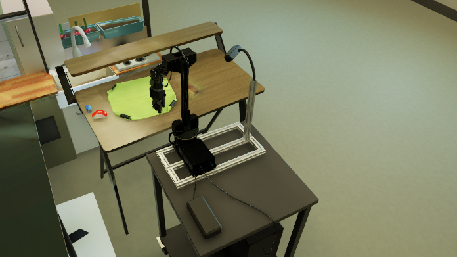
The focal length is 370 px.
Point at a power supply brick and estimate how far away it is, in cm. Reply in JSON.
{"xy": [203, 220], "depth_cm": 117.8}
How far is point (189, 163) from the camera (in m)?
1.298
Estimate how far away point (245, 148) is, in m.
1.463
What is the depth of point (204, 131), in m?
2.389
